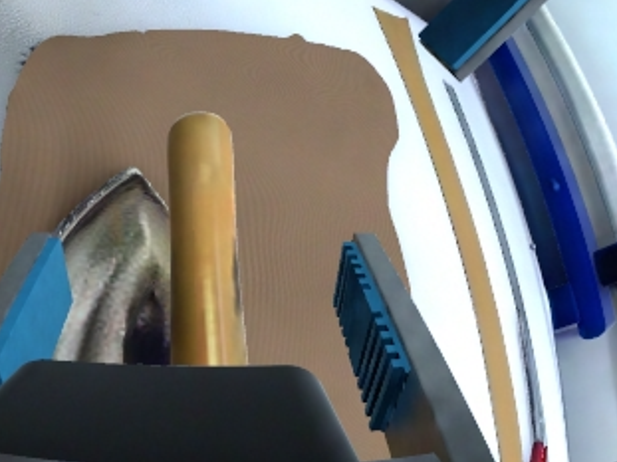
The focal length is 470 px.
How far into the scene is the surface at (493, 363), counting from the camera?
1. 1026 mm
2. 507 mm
2
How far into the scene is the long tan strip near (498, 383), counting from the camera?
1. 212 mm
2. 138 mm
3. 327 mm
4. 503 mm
4
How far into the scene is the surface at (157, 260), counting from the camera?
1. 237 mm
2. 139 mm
1
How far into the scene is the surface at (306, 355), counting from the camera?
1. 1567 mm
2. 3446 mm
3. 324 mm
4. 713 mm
3
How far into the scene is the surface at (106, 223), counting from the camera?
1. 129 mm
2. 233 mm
2
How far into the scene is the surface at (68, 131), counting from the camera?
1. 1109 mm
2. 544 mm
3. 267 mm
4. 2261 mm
3
